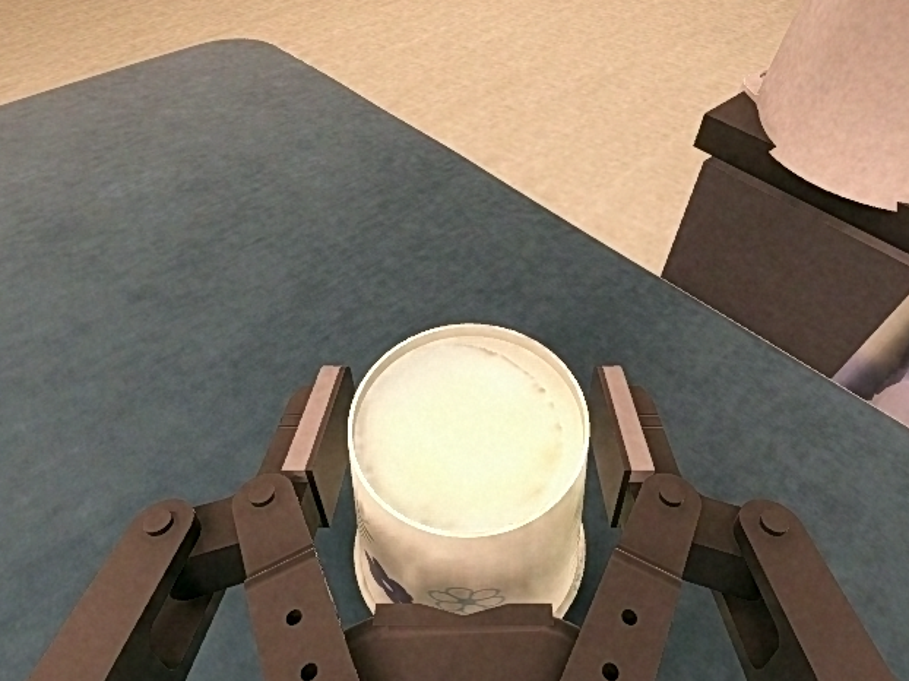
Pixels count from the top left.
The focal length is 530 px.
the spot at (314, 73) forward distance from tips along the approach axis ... 34.4 cm
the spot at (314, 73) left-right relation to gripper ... left
